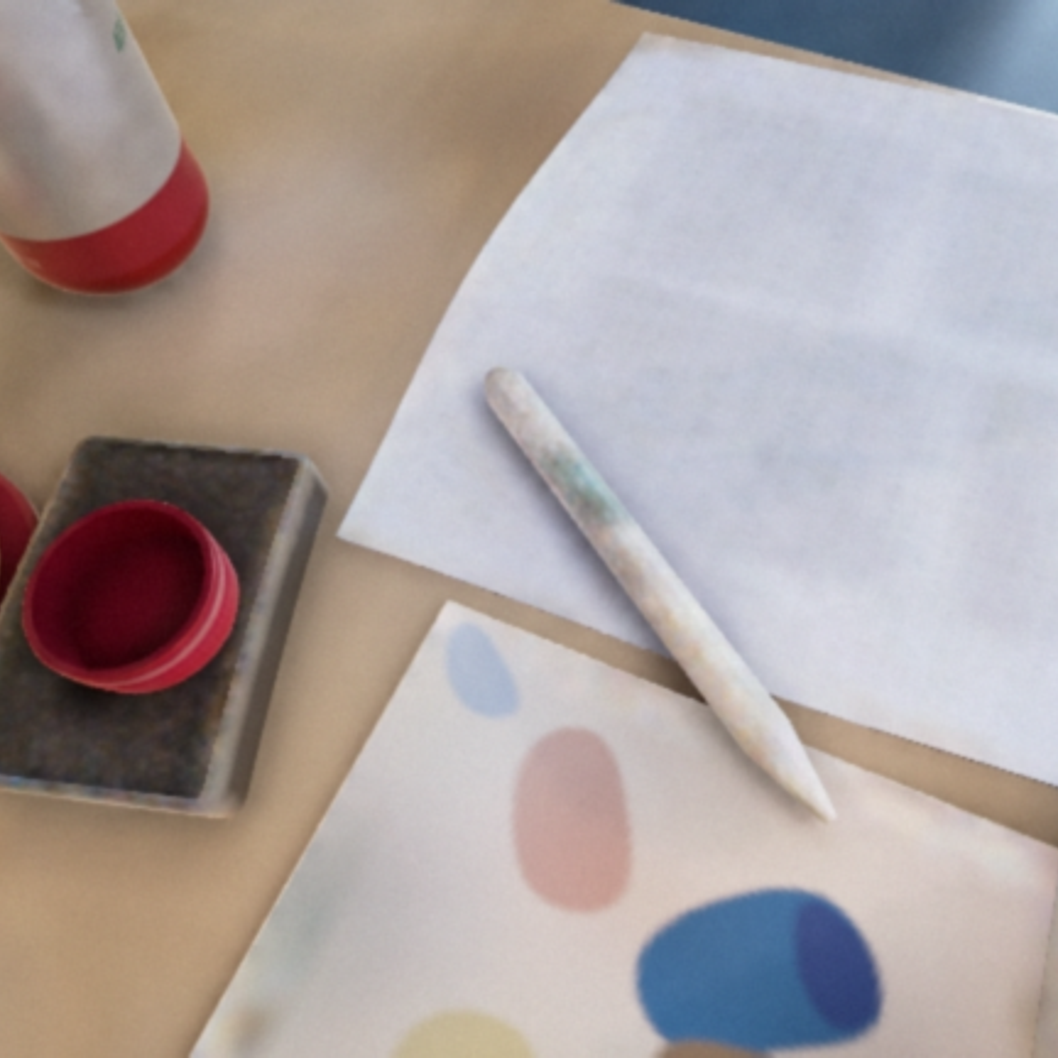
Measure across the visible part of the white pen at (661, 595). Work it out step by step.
True size ≈ 13.8 cm
Edges: (492, 369), (830, 820)
Size in pixels = sqrt((830 - 492)^2 + (820 - 369)^2) = 564 px
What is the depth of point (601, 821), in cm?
17.6
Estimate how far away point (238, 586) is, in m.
0.186
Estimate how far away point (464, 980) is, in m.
0.164
